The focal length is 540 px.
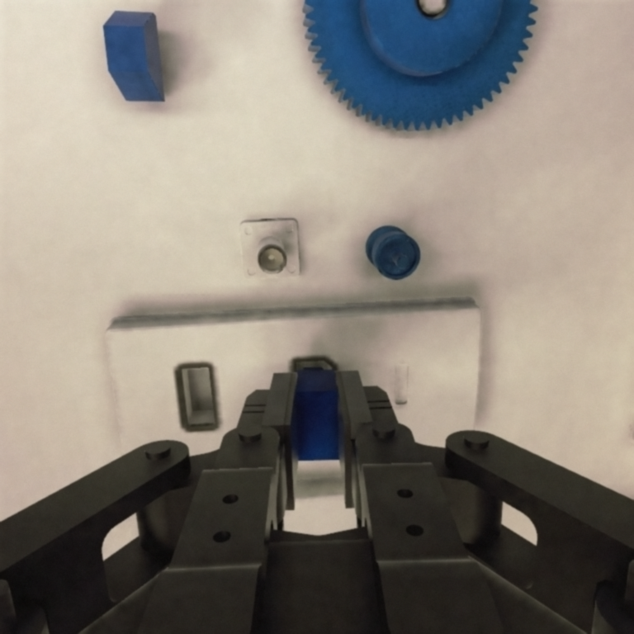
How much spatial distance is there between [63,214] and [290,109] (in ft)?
0.238

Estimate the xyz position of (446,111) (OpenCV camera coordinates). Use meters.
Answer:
(0.036, -0.057, 0.148)

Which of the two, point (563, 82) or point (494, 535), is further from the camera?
point (563, 82)

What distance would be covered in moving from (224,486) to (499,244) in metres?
0.123

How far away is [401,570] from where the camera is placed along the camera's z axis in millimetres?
64

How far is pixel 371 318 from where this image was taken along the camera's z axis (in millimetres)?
166

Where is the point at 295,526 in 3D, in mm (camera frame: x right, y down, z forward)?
(-7, 73, 187)

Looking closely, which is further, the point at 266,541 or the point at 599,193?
the point at 599,193

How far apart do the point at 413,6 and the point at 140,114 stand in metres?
0.078

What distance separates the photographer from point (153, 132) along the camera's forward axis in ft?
0.499

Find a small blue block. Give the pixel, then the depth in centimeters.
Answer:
[134,28], 12.1 centimeters

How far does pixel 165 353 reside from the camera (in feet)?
0.536

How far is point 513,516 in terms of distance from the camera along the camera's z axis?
20.6 cm

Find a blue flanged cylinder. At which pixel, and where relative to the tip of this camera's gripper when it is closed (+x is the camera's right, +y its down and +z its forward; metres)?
[403,258], offset (0.024, -0.043, -0.005)

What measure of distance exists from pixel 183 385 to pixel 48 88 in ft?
0.303

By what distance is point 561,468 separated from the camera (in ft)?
0.323

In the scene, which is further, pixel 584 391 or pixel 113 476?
pixel 584 391

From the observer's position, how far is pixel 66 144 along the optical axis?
0.495 feet

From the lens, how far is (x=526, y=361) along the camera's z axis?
18.6 cm
